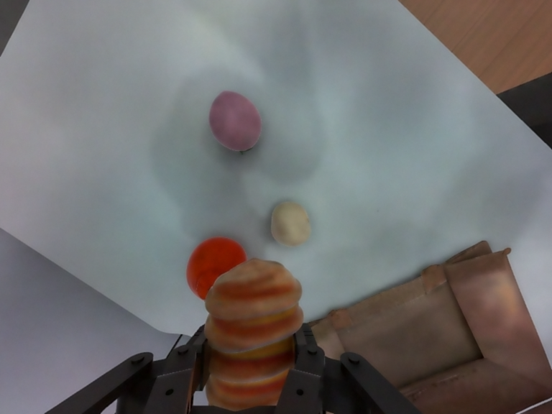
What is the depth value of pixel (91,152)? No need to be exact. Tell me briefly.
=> The depth of pixel (91,152) is 26 centimetres.
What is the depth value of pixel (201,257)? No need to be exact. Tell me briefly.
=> The depth of pixel (201,257) is 22 centimetres.
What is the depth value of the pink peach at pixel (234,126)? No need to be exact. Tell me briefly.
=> The depth of the pink peach at pixel (234,126) is 20 centimetres.
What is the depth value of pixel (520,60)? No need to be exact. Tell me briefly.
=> The depth of pixel (520,60) is 91 centimetres.
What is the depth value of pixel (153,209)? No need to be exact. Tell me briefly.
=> The depth of pixel (153,209) is 27 centimetres.
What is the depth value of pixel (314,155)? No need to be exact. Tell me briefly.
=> The depth of pixel (314,155) is 26 centimetres.
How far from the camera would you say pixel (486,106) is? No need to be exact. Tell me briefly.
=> Relative to the camera, pixel (486,106) sits at a depth of 25 centimetres.
